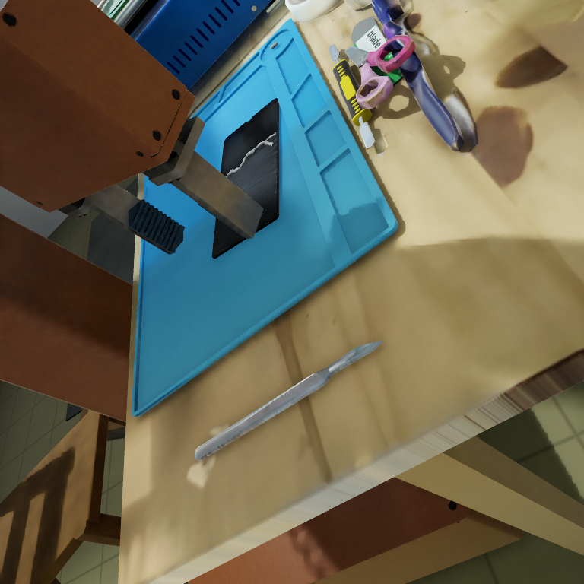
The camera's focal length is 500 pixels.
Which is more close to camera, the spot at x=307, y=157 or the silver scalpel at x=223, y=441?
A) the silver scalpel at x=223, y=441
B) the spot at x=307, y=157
A
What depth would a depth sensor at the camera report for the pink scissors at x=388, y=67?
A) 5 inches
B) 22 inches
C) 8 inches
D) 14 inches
D
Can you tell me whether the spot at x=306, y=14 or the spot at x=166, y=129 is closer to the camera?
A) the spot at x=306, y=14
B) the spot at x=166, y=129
B
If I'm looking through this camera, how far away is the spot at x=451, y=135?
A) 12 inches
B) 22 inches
A
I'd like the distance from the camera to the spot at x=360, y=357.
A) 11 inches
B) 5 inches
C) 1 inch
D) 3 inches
A
